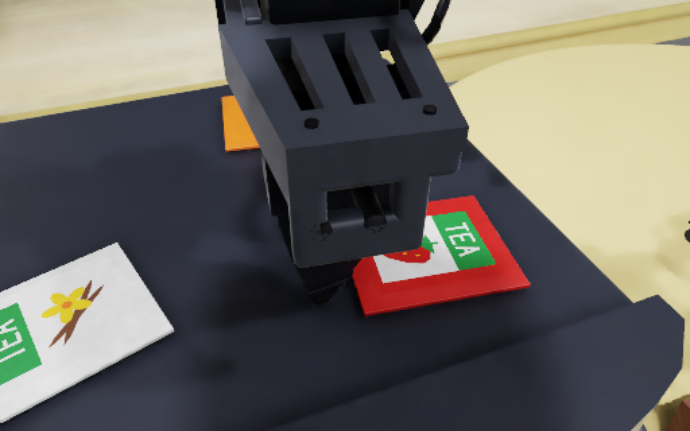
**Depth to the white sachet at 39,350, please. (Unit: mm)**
209mm

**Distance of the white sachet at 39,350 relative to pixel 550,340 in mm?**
196mm

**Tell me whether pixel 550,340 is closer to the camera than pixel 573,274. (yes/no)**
Yes

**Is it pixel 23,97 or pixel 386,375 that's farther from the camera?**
Pixel 23,97

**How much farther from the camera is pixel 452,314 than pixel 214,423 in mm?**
37mm

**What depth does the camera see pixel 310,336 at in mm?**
221mm

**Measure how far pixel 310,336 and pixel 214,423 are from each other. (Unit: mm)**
50mm

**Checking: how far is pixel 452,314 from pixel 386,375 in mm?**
42mm

